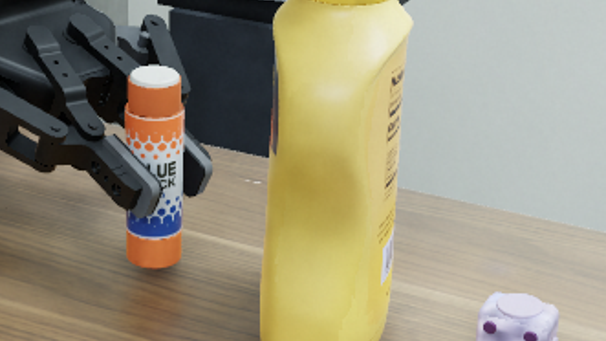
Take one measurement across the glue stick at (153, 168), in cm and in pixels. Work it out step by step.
Actual size ≈ 9.8 cm
Edges: (153, 66), (153, 267)
Apparent size = 267 − 66 = 201 px
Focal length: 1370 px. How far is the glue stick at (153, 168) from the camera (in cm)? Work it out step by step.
Depth = focal length × actual size / apparent size = 1370 × 9.8 / 201 = 66.8 cm
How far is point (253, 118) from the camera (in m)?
1.067
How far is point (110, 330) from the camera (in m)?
0.631
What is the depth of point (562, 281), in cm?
68.8
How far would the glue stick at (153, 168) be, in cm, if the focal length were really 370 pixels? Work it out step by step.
Depth = focal length × actual size / apparent size = 370 × 9.8 / 201 = 18.0 cm
